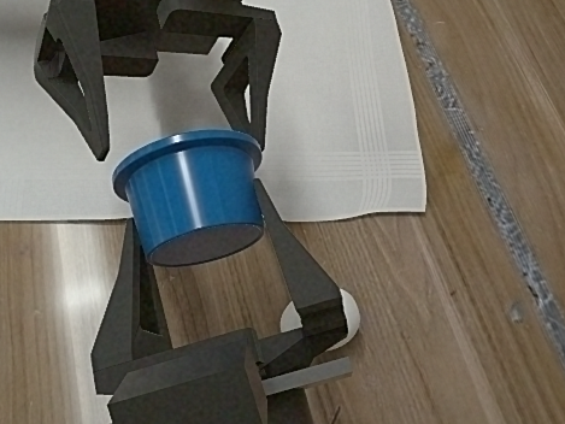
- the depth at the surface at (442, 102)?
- around 53.0 cm
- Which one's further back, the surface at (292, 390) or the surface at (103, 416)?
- the surface at (103, 416)
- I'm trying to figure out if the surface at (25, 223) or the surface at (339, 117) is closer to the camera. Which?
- the surface at (25, 223)
